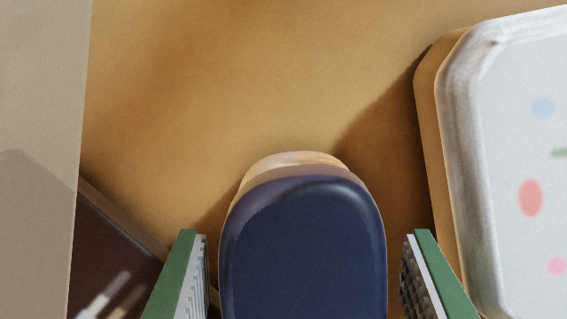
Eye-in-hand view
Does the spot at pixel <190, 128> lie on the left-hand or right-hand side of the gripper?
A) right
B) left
B
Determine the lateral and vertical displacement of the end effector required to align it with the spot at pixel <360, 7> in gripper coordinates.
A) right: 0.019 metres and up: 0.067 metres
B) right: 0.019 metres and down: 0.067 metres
A
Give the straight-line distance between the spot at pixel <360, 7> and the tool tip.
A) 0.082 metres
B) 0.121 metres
A
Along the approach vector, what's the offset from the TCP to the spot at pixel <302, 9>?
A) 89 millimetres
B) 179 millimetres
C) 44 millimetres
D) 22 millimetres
C
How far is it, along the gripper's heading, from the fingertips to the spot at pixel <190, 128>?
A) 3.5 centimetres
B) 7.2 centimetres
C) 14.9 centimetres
A
